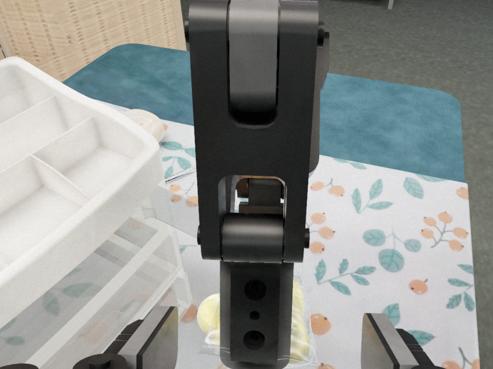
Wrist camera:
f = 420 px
### From the tips of the fingers, how far forward along the approach axis is the spot at pixel 72,101 (centimeters)? Digits only.
19.3

### How much should the claw move across and up or down to aim at the spot at pixel 72,101 (centimeters)? Digits only. Use signs: + is right and down.
-15.7, -10.0

### Which side of the fingers is the spot at pixel 390,319 on, and how far over (centimeters)? Digits only. Use signs: + is right.
12.3

### 20 cm forward along the gripper axis — would that still leave it short of the spot at pixel 390,319? (yes/no)
Yes.

